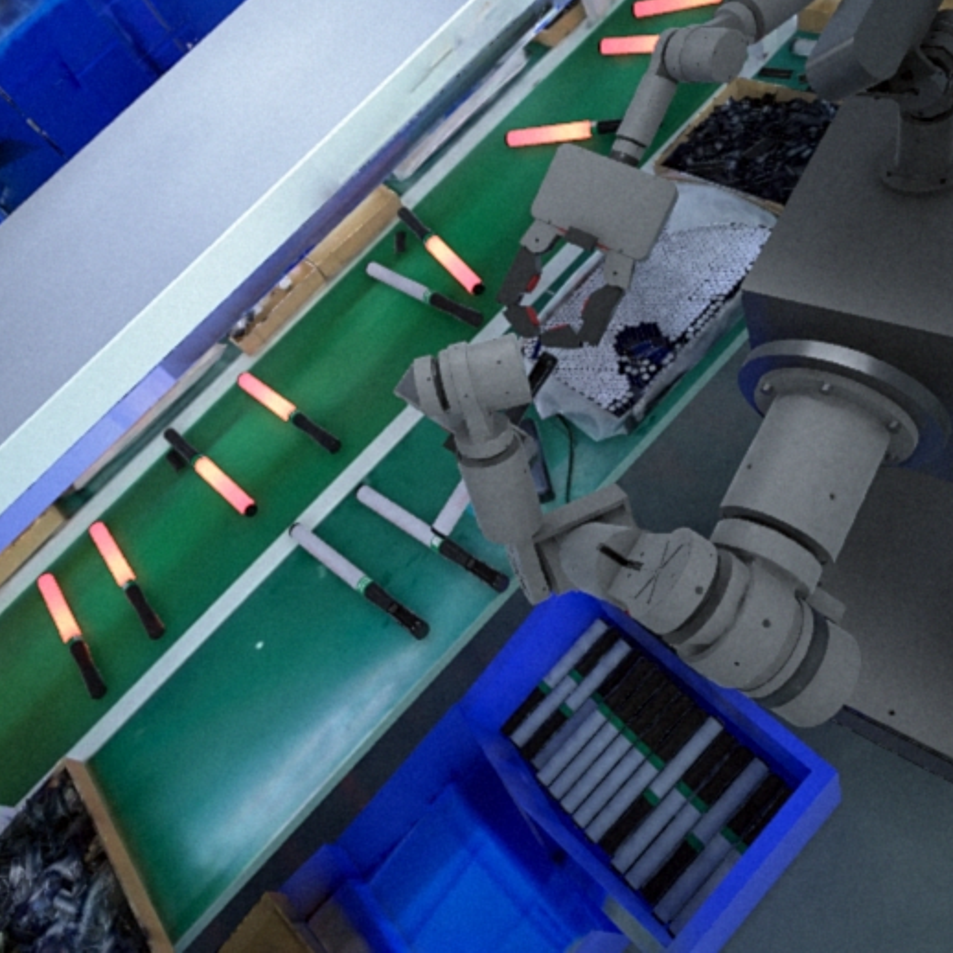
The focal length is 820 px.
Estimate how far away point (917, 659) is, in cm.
127.2
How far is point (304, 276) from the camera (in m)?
1.85
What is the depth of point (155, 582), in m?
1.56
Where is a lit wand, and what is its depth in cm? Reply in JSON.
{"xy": [199, 464], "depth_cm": 163.7}
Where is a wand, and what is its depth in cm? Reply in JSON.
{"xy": [624, 823], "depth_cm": 153.6}
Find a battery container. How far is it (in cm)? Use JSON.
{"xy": [609, 424], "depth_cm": 127.6}
